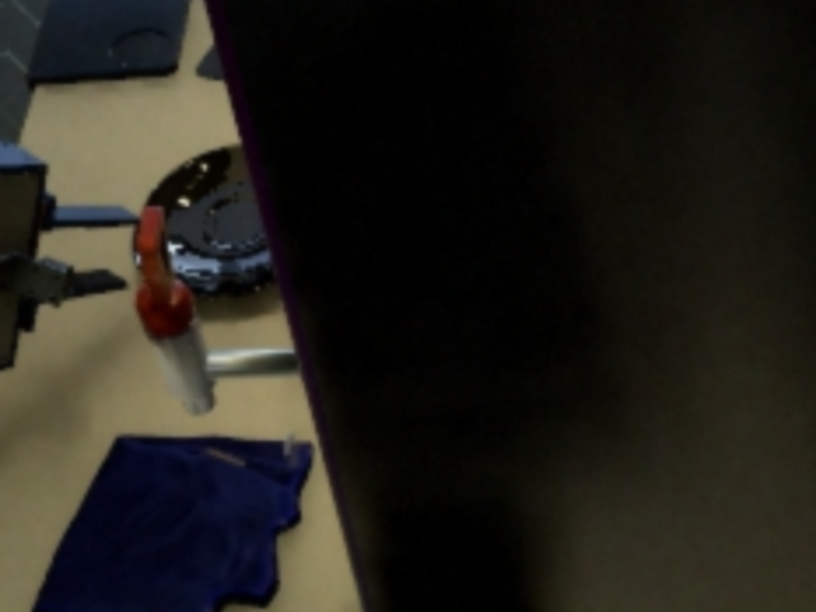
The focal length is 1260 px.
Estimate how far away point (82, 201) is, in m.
1.110
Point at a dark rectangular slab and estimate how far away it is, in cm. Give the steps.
Location: (103, 33)
Edges: (39, 30), (189, 16)
Apparent span = √((189 − 39)² + (30 − 16)²) = 151 px
Real span ≈ 15.0 cm
Distance = focal length × real span ÷ apparent span = 1260 × 15.0 ÷ 151 = 125.2 cm
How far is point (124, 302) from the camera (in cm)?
102.7
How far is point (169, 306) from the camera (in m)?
0.598
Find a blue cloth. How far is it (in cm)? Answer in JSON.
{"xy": [176, 543], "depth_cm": 85.8}
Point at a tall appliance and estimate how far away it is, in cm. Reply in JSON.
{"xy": [642, 274], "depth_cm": 47.3}
